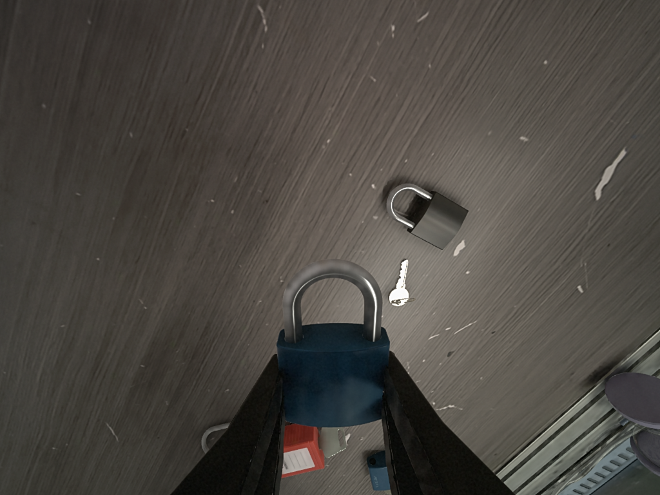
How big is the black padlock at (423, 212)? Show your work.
Real size ~ 5.3 cm
Edges: (390, 193), (457, 231)
Apparent size = sqrt((457 - 390)**2 + (231 - 193)**2) = 77 px
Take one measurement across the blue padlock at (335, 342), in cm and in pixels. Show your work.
Real size ~ 3.7 cm
Edges: (276, 342), (389, 342)
Apparent size = 389 - 276 = 113 px
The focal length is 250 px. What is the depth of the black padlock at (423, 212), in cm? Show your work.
Distance from the camera = focal length * real size / apparent size = 250 * 5.3 / 77 = 17.2 cm
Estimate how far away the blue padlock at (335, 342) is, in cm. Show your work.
Distance from the camera = focal length * real size / apparent size = 250 * 3.7 / 113 = 8.2 cm
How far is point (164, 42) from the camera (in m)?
0.139
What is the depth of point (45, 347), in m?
0.194
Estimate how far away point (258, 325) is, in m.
0.200
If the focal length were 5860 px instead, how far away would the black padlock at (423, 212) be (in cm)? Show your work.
Distance from the camera = focal length * real size / apparent size = 5860 * 5.3 / 77 = 403.4 cm
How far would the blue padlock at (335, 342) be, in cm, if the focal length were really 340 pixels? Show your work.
Distance from the camera = focal length * real size / apparent size = 340 * 3.7 / 113 = 11.1 cm
